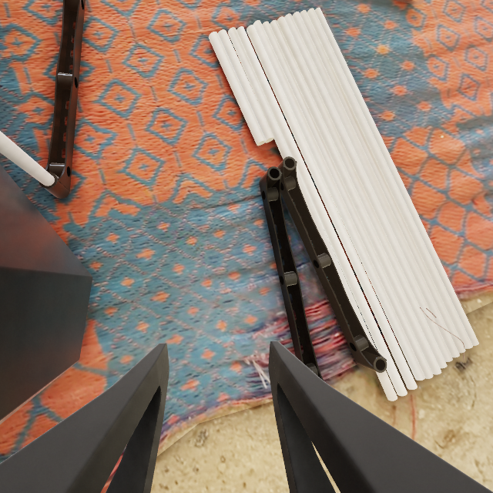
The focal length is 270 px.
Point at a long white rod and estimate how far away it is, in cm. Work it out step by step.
Pixel: (388, 249)
Edges: (279, 17), (443, 368)
Size in pixels = √((443 - 279)² + (368 - 17)²) = 387 px
Real size ≈ 57.4 cm
Distance = focal length · real size / size in pixels = 270 · 57.4 / 387 = 40.0 cm
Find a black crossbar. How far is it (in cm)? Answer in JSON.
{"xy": [269, 196], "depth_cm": 36.3}
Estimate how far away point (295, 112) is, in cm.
39.8
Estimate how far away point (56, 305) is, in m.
0.212
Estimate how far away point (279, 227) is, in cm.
37.5
